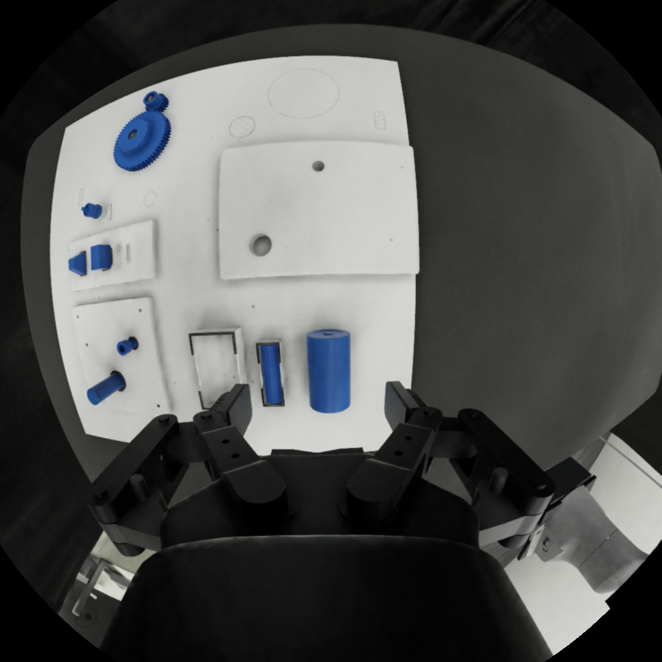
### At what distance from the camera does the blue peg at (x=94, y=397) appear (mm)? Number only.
166

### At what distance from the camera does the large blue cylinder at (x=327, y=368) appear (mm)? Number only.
189

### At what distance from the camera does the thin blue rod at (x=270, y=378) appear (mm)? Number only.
207

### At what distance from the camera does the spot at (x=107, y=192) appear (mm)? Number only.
173

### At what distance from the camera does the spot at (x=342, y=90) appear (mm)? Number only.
171

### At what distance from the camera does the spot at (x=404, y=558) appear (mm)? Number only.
22

